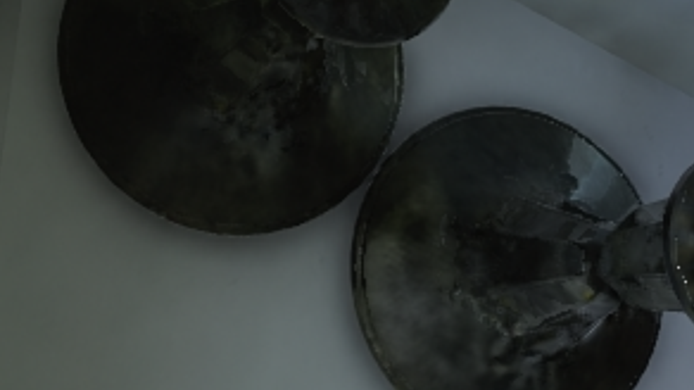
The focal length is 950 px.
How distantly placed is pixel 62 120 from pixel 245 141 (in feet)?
0.153

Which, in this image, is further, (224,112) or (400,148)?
(400,148)

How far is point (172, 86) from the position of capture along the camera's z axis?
227mm

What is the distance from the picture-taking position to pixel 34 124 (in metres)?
0.229

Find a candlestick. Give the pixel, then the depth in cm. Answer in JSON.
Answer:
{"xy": [533, 296], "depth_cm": 23.8}

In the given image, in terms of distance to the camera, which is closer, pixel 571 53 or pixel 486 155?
pixel 486 155

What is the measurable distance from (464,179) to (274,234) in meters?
0.052

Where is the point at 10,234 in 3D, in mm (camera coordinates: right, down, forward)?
(-82, 10, 224)

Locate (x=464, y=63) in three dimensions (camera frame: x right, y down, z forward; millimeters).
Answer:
(33, -38, 275)

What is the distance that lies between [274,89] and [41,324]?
8.0 centimetres

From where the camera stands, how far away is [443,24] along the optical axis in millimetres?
275

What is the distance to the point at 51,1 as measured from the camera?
234 millimetres

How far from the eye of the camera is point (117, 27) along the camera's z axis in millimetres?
229

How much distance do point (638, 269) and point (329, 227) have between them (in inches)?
3.23

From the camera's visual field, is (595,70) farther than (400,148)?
Yes

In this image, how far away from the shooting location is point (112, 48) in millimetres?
229

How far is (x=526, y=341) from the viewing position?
9.82 inches

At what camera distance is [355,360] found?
9.94 inches
